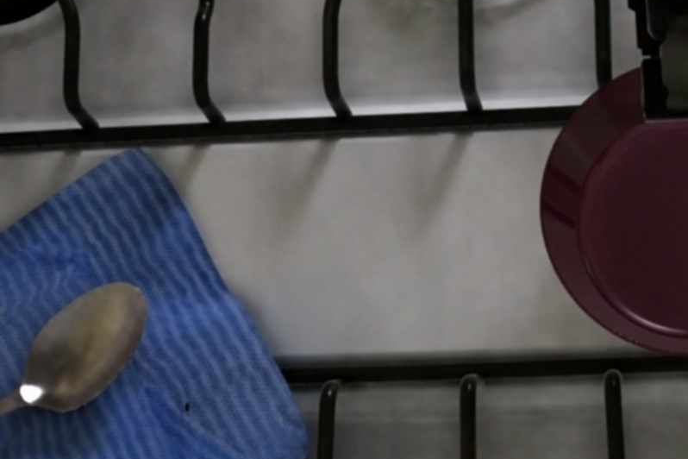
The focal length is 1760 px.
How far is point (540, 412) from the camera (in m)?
0.75
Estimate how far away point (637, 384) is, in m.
0.74
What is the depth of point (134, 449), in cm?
71.0
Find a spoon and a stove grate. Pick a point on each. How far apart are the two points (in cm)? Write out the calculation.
Spoon: pixel (112, 337), depth ~ 71.7 cm
Stove grate: pixel (71, 97), depth ~ 76.2 cm
Offset in the image plane ~ 10.2 cm
Depth offset = 76.2 - 71.7 = 4.5 cm
Straight-line distance = sqrt(offset in the image plane**2 + depth offset**2) = sqrt(10.2**2 + 4.5**2) = 11.1 cm
